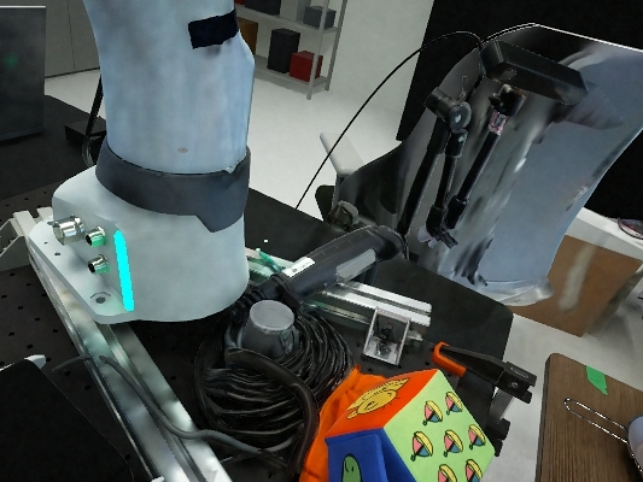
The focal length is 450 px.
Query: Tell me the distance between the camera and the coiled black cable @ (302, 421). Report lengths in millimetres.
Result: 384
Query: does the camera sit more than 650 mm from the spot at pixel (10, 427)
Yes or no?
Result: No
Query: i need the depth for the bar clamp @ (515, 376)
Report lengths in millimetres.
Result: 458
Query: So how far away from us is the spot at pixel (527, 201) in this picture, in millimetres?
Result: 852
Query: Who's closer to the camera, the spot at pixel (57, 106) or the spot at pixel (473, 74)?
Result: spot at pixel (473, 74)
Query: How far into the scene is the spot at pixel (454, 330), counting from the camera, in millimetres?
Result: 567
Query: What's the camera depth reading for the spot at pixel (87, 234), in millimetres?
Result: 376
